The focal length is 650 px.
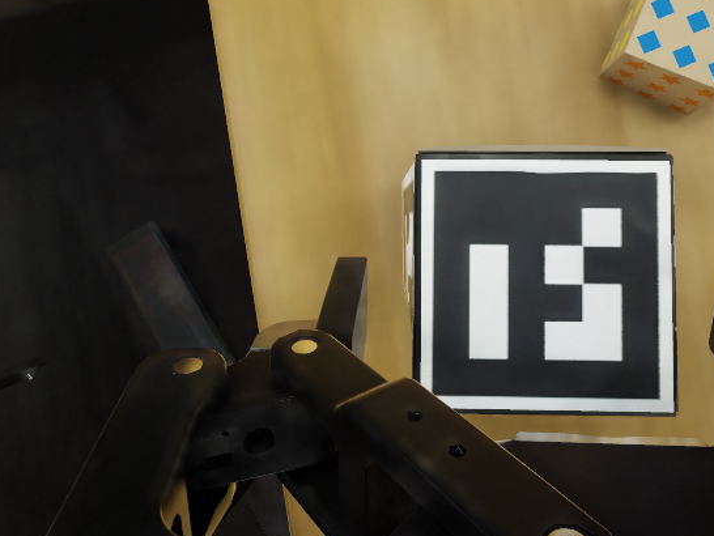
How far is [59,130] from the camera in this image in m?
0.993

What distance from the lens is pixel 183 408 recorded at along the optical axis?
102mm

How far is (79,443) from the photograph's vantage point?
3.312 feet

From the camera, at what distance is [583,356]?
138mm

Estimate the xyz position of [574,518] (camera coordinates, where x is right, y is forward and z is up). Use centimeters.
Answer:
(2.5, 7.6, -2.8)

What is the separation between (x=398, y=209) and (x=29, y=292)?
3.090 feet

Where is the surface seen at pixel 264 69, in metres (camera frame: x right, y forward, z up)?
(-0.028, 0.204, 0.063)

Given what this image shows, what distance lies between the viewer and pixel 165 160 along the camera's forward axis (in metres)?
0.973

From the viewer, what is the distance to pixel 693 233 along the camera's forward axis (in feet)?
0.614

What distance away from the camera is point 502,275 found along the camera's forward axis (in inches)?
5.50

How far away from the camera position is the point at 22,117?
100.0 centimetres

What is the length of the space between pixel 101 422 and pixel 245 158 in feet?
2.937

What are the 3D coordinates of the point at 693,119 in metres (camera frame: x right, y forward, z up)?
(0.103, 0.185, 0.046)

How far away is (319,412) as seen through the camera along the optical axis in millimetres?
103

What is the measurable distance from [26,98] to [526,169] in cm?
102.9
